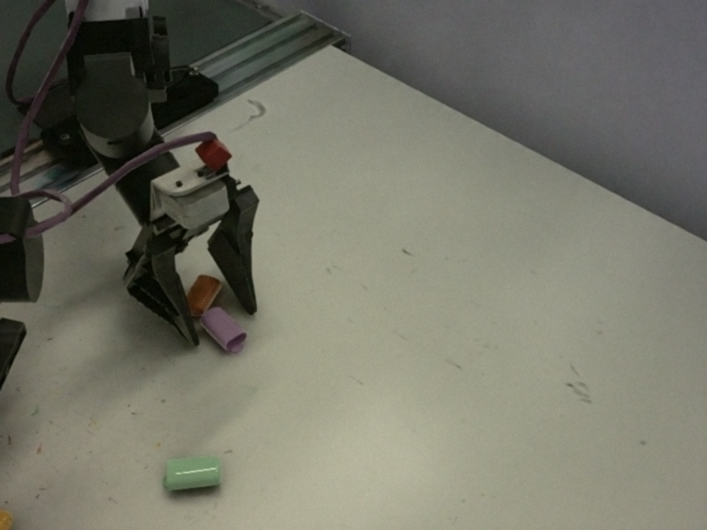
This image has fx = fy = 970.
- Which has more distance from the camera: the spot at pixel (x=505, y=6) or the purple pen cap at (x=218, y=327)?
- the spot at pixel (x=505, y=6)
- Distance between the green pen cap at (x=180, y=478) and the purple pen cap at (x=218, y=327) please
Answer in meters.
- 0.154 m
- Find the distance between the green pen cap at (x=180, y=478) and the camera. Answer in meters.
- 0.739 m
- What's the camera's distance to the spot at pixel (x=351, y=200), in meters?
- 1.002 m
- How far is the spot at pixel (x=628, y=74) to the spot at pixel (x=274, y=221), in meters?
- 0.382 m
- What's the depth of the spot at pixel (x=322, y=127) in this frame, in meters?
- 1.089 m
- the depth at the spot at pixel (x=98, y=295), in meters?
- 0.896 m
